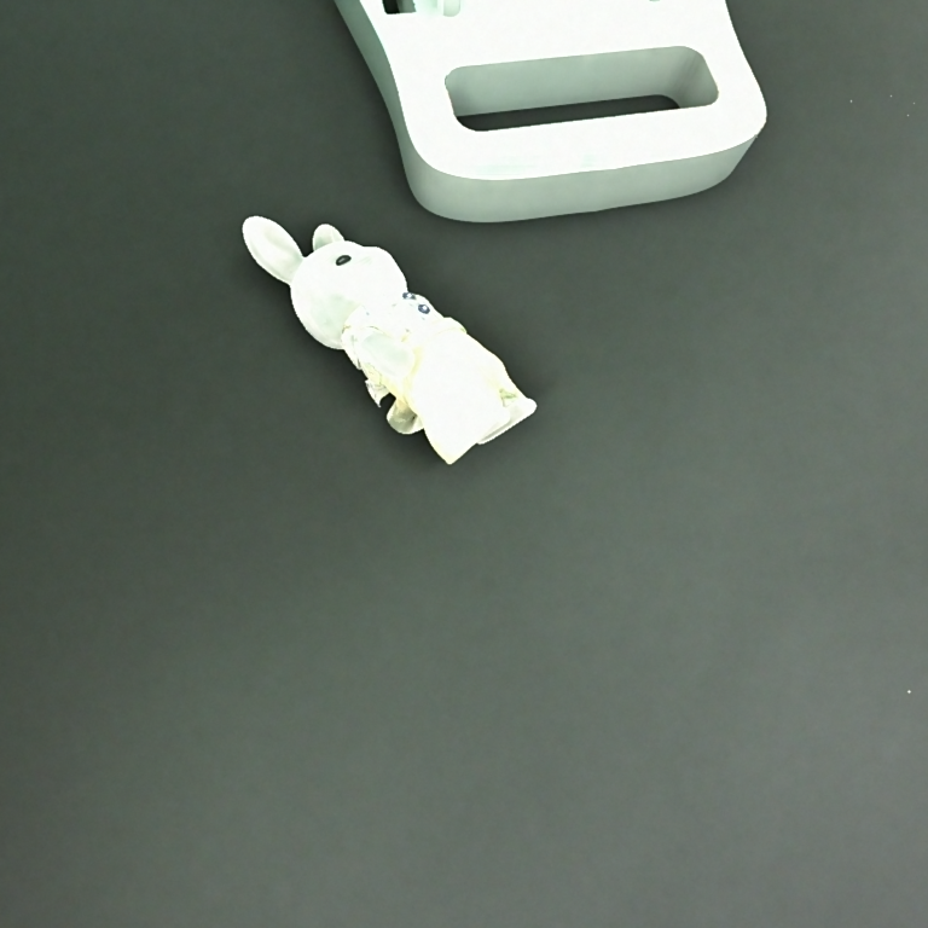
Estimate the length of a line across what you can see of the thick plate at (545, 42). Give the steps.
Actual size ≈ 13.1 cm
Edges: (389, 111), (765, 111)
Size in the image = 765 - 389 = 376 px
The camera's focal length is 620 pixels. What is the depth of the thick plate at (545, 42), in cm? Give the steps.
Depth = focal length × actual size / size in the image = 620 × 13.1 / 376 = 21.6 cm
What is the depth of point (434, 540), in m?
0.184
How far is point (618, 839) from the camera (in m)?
0.166
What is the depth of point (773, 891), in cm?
16.7
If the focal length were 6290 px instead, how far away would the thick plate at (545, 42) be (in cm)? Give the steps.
Depth = focal length × actual size / size in the image = 6290 × 13.1 / 376 = 219.1 cm
